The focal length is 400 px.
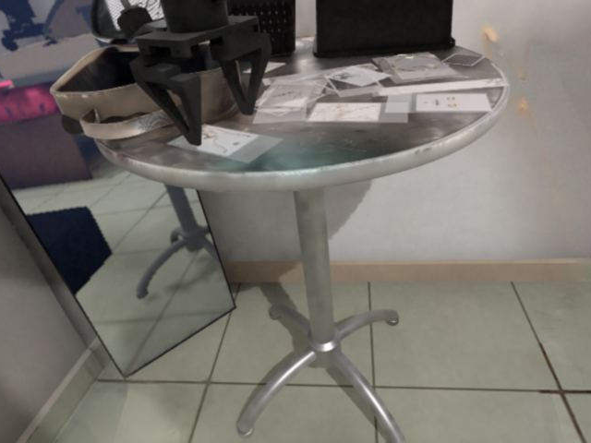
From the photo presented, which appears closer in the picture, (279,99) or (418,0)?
(279,99)

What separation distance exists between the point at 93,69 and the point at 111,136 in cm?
23.6

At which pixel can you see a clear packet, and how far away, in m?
[406,70], 0.568 m

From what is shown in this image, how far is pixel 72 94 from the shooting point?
461 millimetres

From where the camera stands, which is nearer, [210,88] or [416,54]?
[210,88]

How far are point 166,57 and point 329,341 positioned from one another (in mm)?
759

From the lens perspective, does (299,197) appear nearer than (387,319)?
Yes

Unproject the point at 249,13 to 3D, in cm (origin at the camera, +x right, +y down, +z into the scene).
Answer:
(-7.8, -35.9, 68.7)

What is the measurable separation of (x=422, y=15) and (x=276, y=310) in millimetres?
842

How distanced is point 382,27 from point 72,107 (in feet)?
1.595

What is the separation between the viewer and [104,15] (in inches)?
24.76

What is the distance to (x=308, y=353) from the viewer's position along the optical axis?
38.10 inches

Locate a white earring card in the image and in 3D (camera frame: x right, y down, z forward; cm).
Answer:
(423,100), at (15.9, -15.0, 48.4)

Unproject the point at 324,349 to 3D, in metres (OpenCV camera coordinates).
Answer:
(0.071, 0.309, 0.954)

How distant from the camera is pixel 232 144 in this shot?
1.420 ft

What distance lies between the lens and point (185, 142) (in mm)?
449

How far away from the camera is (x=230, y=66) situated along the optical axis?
442mm

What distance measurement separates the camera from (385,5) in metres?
0.641

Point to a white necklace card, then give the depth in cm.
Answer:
[213, 142], 44.2 cm

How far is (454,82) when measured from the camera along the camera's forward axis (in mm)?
524
